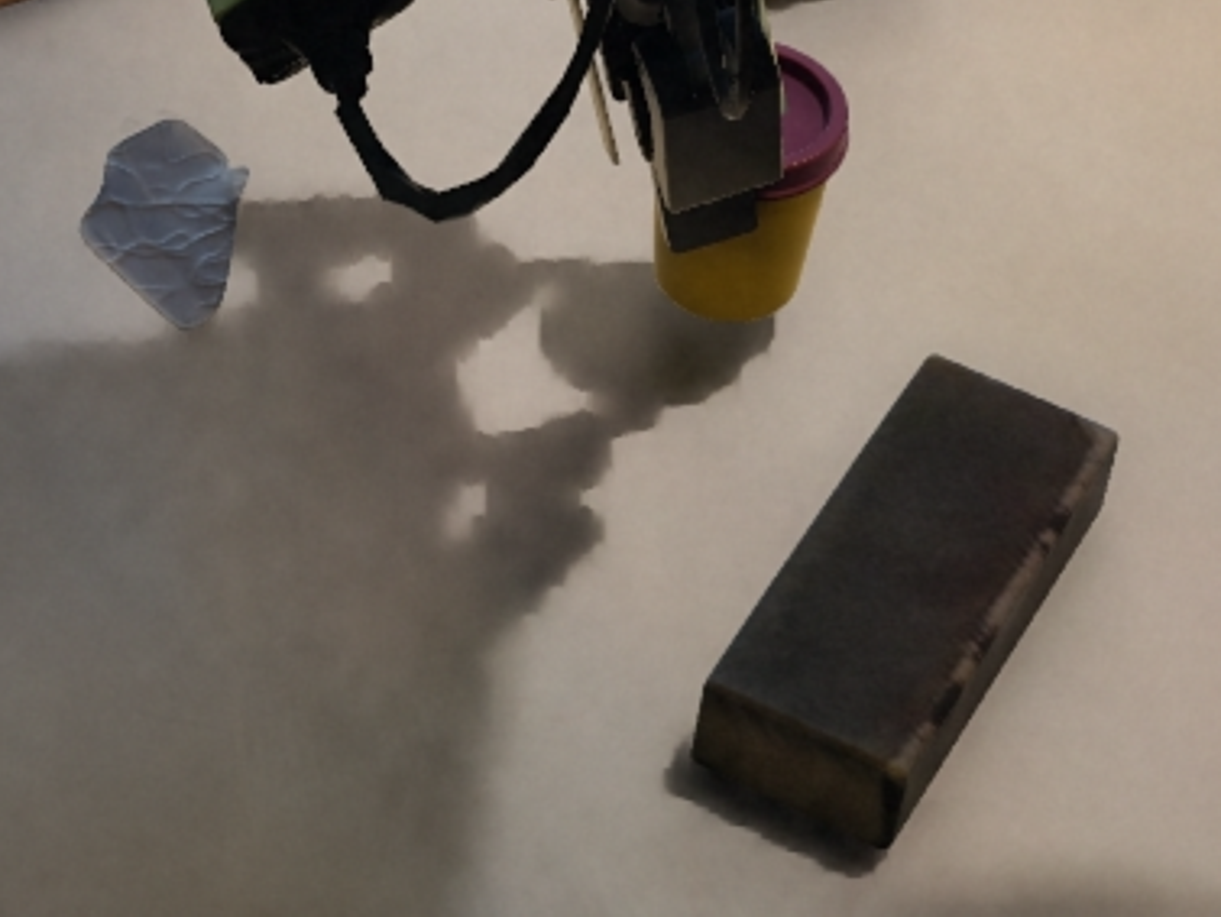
width across the black eraser block: 5.4 cm
